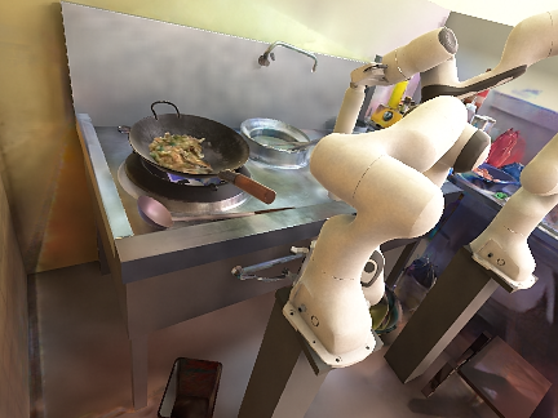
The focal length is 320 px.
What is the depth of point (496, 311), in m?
1.52
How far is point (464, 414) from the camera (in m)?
1.40
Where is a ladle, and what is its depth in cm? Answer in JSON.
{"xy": [154, 210], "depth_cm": 84.8}
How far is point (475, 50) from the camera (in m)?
1.83
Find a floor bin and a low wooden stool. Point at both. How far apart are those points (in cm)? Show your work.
Floor bin: pixel (193, 376), depth ≈ 111.0 cm
Low wooden stool: pixel (495, 382), depth ≈ 126.6 cm
Difference across the image ≈ 115.1 cm
Depth difference = 126.6 - 111.0 = 15.6 cm
Straight-line distance = √(difference across the image² + depth difference²) = √(115.1² + 15.6²) = 116.2 cm
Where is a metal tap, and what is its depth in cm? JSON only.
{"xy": [264, 58], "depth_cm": 134.6}
